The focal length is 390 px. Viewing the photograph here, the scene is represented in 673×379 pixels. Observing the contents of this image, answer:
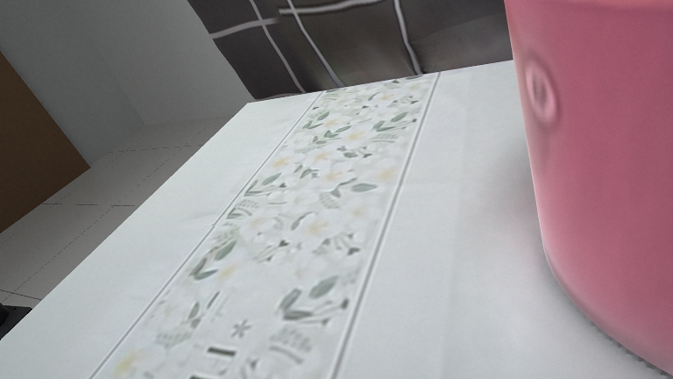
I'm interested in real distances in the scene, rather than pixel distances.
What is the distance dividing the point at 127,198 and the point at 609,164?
7.914 ft

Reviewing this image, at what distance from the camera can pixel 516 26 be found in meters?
0.131

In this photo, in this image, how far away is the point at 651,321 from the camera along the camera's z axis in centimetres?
13.7

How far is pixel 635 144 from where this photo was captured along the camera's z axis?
0.339 feet

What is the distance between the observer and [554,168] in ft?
0.469

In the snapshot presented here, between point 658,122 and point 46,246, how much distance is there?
2.497 meters

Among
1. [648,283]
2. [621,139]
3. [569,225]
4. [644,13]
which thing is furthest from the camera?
[569,225]

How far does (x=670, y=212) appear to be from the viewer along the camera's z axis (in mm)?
106

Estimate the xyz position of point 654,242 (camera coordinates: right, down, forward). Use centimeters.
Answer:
(9.5, 1.6, 11.7)

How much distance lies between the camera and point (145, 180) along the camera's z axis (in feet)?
7.593

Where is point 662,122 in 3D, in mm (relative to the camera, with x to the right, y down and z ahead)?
(79, -16, 94)

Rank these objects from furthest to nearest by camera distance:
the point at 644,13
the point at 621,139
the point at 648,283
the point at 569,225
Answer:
the point at 569,225 > the point at 648,283 > the point at 621,139 > the point at 644,13

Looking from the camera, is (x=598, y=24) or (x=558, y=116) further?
(x=558, y=116)

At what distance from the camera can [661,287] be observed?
0.409 feet

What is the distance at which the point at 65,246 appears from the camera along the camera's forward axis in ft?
6.365

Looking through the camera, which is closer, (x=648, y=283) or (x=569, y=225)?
(x=648, y=283)

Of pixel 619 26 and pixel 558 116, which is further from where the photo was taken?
pixel 558 116

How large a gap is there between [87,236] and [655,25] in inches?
90.95

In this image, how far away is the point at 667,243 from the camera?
4.45 inches

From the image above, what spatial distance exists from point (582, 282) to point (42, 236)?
259.3 cm

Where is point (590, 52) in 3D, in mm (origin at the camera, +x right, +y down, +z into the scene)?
(65, -35, 101)

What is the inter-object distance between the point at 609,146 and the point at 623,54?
0.028 meters
